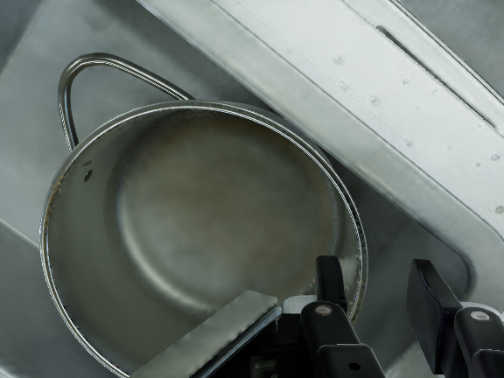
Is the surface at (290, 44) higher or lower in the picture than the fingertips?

In the picture, the surface at (290, 44) appears higher than the fingertips.

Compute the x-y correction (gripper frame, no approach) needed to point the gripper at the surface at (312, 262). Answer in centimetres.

The sideways and vertical offset from the gripper's axis to the surface at (312, 262) is 2 centimetres left and 3 centimetres down.

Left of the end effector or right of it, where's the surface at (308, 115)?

Compared with the jaws, the surface at (308, 115) is off to the left.

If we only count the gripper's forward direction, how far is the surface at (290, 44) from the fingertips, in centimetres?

The fingertips would draw level with the surface at (290, 44) after a forward move of 1 centimetre.

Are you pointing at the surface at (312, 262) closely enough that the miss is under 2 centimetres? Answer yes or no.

No

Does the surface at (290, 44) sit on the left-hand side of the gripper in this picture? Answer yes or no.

Yes

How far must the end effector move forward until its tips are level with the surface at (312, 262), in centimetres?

Along the gripper's pointing direction, the surface at (312, 262) lies ahead of the fingertips by 7 centimetres.

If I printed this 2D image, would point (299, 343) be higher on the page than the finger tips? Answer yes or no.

No.

